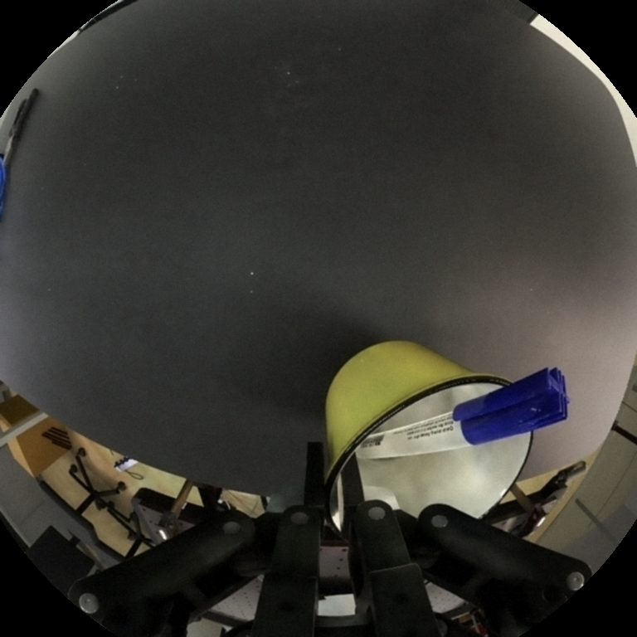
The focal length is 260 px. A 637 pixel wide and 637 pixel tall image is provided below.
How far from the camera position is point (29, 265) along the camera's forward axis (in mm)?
178

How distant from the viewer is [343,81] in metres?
0.151

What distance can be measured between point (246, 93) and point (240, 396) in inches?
10.01

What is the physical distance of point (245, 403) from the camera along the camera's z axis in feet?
0.644

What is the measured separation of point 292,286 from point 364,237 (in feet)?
0.202

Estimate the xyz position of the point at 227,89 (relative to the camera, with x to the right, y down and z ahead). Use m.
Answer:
(-0.078, -0.197, 0.152)

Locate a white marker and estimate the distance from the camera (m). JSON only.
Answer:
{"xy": [450, 438], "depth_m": 0.079}

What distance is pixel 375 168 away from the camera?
0.542 ft

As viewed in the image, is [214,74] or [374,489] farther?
[214,74]

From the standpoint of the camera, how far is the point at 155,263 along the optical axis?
178 millimetres

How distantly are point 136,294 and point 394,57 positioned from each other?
316 millimetres

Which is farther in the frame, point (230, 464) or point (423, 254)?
point (230, 464)

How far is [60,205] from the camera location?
167 mm

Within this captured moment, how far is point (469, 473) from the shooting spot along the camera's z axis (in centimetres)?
10.8

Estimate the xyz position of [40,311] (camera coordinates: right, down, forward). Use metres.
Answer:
(-0.345, -0.009, 0.187)

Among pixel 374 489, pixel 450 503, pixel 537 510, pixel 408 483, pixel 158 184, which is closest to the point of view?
pixel 374 489

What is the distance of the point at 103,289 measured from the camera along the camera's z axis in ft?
0.598

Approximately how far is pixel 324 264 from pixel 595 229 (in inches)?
12.79
